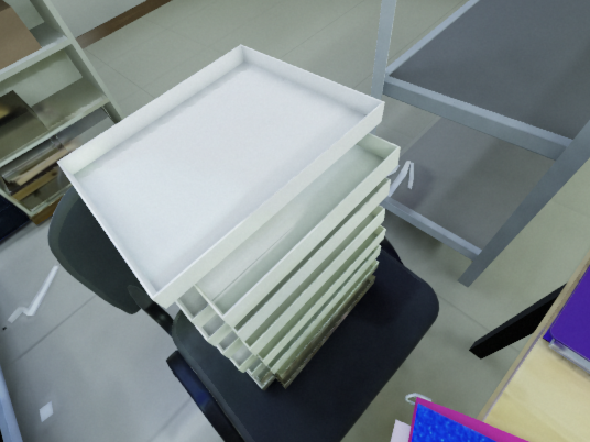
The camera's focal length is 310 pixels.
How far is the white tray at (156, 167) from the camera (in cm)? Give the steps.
Real span ≈ 31.6 cm
Edge pixels: (109, 237), (302, 69)
Span in pixels = √((302 − 109)² + (237 − 69)²) = 256 px
Depth = focal length × real span ÷ span in pixels = 310 × 31.6 ÷ 256 = 38.3 cm
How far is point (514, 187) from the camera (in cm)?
101.3
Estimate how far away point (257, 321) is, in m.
0.325
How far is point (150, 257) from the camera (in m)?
0.308
